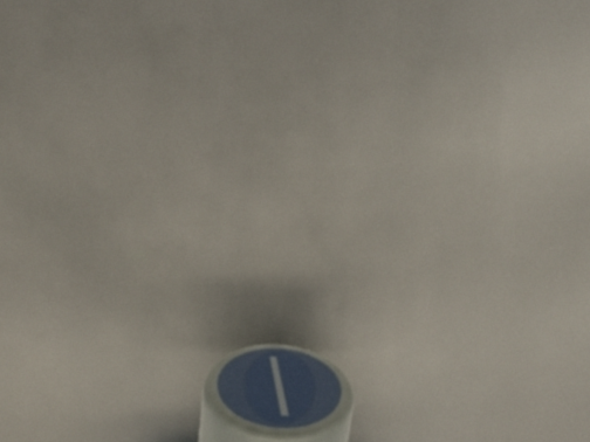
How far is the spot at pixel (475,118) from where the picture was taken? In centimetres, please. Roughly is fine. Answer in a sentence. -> The camera is 12 centimeters from the spot at pixel (475,118).
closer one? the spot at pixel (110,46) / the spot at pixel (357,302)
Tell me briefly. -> The spot at pixel (110,46), I think.
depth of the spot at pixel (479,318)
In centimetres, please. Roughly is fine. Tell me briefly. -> 14 centimeters, roughly.
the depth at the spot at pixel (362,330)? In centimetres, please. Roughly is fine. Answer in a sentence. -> Its depth is about 14 centimeters.
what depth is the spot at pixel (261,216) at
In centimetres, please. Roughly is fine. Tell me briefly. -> Roughly 13 centimeters.
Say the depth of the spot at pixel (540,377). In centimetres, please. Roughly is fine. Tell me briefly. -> Estimated at 15 centimeters.
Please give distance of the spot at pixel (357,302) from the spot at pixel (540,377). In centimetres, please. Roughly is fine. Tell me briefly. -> 6 centimeters or so.
